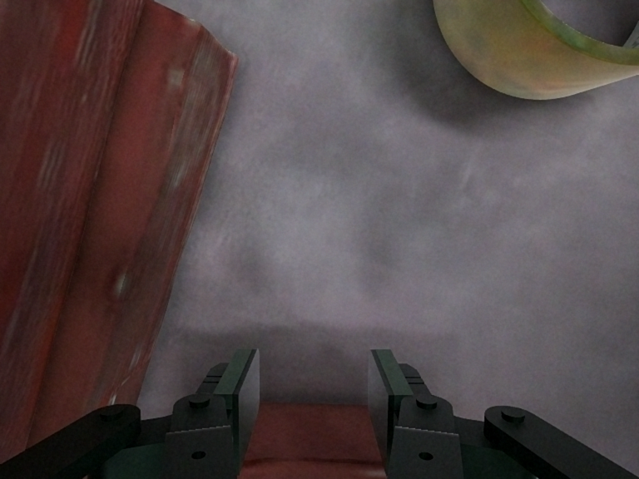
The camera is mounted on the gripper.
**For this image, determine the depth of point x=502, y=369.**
Approximately 19.9 centimeters

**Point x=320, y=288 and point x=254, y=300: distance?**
Approximately 2.8 centimeters

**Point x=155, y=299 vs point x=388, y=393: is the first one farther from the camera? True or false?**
True

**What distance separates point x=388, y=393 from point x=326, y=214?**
Approximately 8.8 centimeters

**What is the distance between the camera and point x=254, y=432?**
Approximately 17.2 centimeters

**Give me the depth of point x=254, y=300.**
Approximately 19.4 centimeters

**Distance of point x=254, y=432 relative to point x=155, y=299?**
Approximately 6.2 centimeters

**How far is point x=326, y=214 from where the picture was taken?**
Approximately 18.9 centimeters

